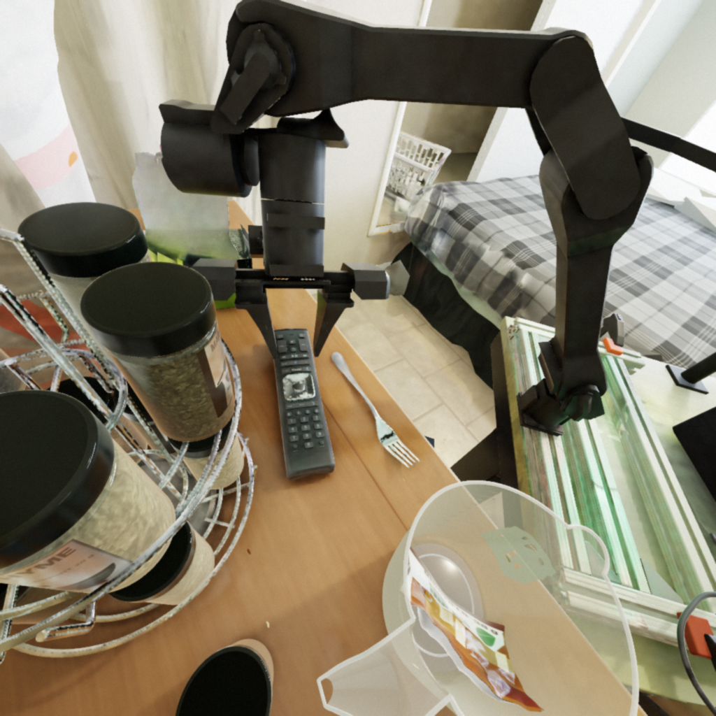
Prompt: Let me know the depth of the black remote at [305, 431].
Response: approximately 32.0 cm

Prompt: How far does the laundry basket at [410, 180] lie from the point of view of this shot?
Response: approximately 195.0 cm

Prompt: Is point [407, 366] nearer than 400 cm to the camera or not? Reply YES or NO.
Response: YES

Prompt: How far are the wire spice rack at [198, 513] and the utensil at [382, 431] from each other?
Response: approximately 19.7 cm

Prompt: In this image, which is closer: the wire spice rack at [198, 513] or the utensil at [382, 431]?
Response: the wire spice rack

Prompt: Estimate the distance between the camera and point [49, 381].
Response: approximately 29.3 cm

Prompt: Give the range difference of point [454, 389] relative to point [707, 662].
Response: approximately 122.5 cm

Prompt: How far back is point [379, 202] relative to point [554, 290], as seen by the camera?
Response: approximately 46.7 cm

